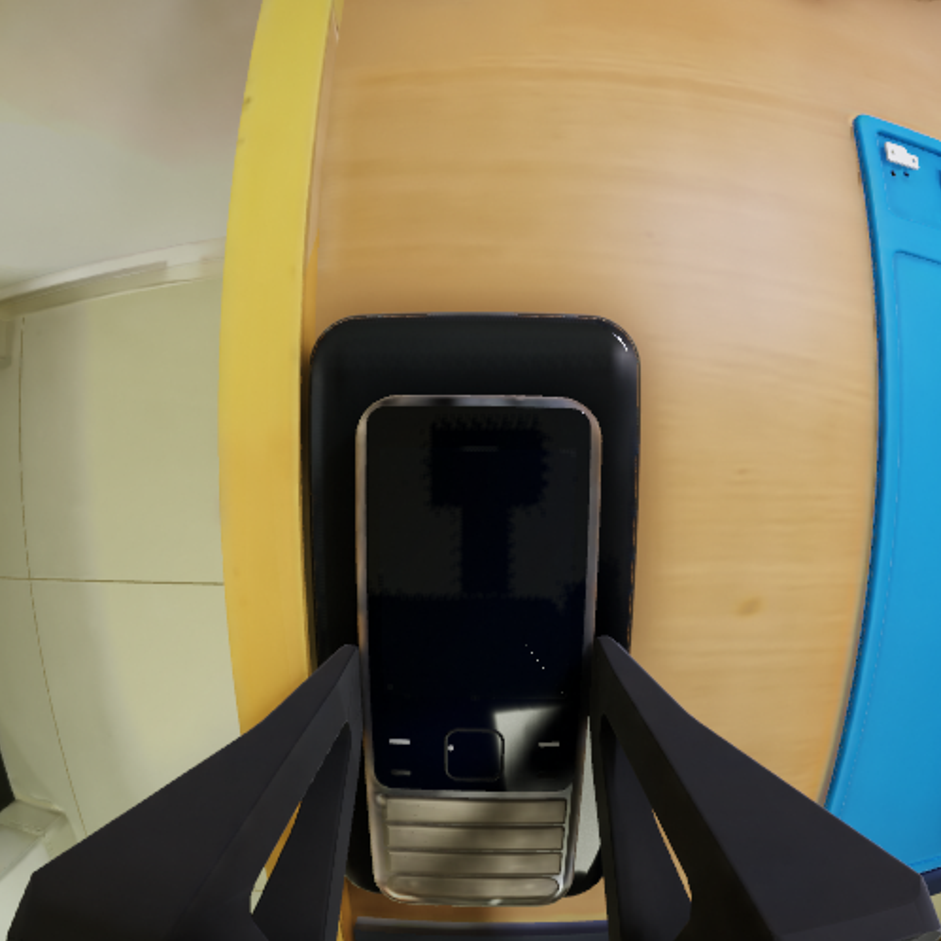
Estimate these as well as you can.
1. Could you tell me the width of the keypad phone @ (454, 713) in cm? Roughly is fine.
4
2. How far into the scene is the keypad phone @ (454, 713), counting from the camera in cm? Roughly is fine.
11
